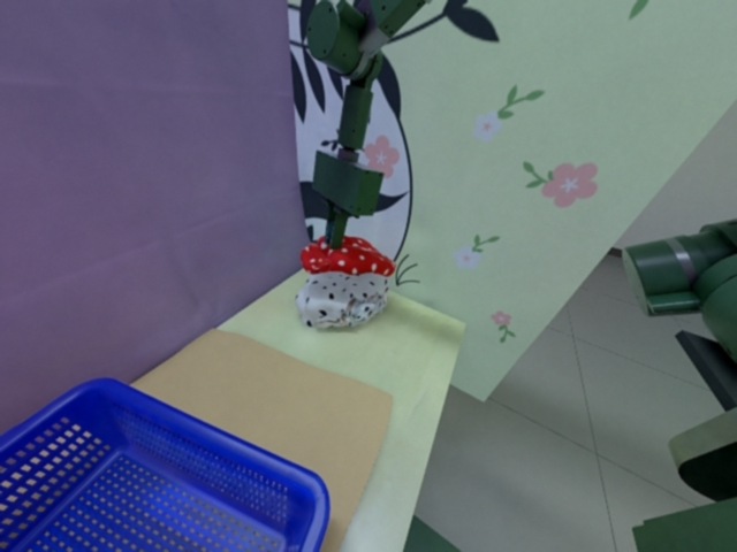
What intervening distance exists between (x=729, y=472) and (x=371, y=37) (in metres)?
0.47

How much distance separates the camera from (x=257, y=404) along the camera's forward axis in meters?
0.40

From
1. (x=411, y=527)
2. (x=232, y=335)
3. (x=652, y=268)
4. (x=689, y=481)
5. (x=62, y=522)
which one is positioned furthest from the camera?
(x=411, y=527)

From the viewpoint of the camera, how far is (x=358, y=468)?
345mm

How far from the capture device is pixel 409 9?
266 millimetres

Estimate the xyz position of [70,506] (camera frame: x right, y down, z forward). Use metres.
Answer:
(-0.356, 0.276, 0.284)

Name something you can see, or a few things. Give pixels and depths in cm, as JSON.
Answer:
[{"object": "white dotted red cloth", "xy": [357, 260], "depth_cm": 46.0}, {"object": "blue plastic basket", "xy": [197, 468], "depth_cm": 29.7}]

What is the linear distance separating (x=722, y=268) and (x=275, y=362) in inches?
22.83

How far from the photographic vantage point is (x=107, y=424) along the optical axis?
316mm

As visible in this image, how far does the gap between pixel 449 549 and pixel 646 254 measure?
84.9 cm

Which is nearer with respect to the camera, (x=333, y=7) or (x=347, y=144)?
(x=333, y=7)

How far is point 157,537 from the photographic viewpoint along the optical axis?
27.1cm

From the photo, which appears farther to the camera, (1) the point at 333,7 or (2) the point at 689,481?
(1) the point at 333,7

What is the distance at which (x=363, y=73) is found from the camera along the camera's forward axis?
0.33m

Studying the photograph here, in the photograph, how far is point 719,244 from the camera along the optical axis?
22.3cm

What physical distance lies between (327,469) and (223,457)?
150 millimetres

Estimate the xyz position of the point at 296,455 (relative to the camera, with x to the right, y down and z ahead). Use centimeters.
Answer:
(-10.6, 26.6, 35.1)

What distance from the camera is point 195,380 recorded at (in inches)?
16.71
